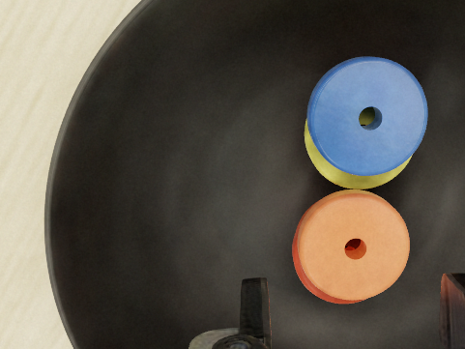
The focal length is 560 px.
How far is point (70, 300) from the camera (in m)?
0.158
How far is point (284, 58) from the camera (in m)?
0.200
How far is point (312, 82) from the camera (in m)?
0.205
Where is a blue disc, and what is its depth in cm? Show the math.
Position in the image: (364, 81)
Opposite edges: (324, 158), (410, 72)
Apparent span = sqrt((410 - 324)**2 + (158 - 72)**2) = 122 px
Real span ~ 3.7 cm
Distance from the camera = focal length * real span / apparent span = 560 * 3.7 / 122 = 17.0 cm
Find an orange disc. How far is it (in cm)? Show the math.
Position in the image: (324, 244)
Opposite edges: (297, 245), (409, 245)
Apparent span = 409 - 297 = 112 px
Real span ~ 3.7 cm
Distance from the camera = focal length * real span / apparent span = 560 * 3.7 / 112 = 18.5 cm
